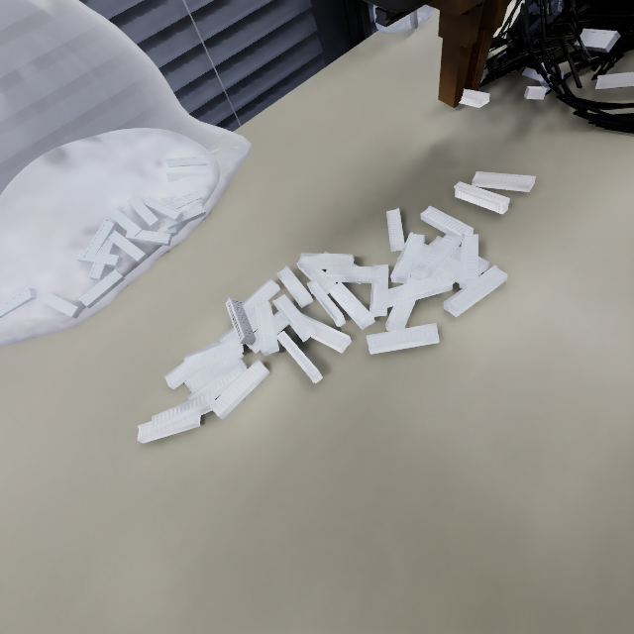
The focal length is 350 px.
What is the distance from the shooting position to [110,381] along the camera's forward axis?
0.650 ft

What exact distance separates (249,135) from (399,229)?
0.225 meters

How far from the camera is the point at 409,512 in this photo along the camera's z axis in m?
0.119

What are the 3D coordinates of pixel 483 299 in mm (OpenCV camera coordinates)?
(76, -8, 159)

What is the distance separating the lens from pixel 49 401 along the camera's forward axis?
0.203 m

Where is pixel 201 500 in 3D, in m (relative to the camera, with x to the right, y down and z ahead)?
(-0.047, 0.075, 0.143)

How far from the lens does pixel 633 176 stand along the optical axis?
17.5 cm

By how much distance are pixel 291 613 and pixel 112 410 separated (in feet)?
0.433

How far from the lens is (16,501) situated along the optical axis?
169mm

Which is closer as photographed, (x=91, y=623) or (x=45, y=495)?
(x=91, y=623)

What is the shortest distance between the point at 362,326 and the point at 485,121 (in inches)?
7.19

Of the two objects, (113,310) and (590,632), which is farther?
(113,310)

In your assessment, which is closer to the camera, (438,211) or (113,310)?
(438,211)

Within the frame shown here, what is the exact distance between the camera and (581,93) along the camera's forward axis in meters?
0.227

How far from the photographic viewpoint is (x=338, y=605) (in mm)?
110

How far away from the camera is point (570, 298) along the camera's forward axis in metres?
0.147

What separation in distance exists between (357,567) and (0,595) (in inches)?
5.91
